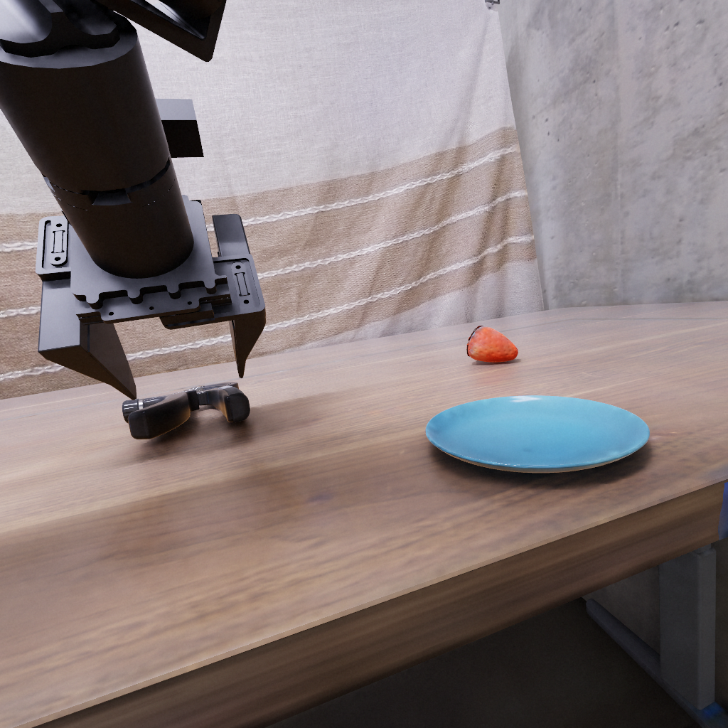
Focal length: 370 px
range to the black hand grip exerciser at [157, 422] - 0.274m.
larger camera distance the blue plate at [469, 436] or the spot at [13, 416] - The spot at [13, 416].
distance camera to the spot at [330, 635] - 0.098m.
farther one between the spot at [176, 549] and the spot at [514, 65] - The spot at [514, 65].
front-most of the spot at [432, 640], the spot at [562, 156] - The spot at [432, 640].
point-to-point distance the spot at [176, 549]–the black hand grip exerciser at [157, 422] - 0.162m.
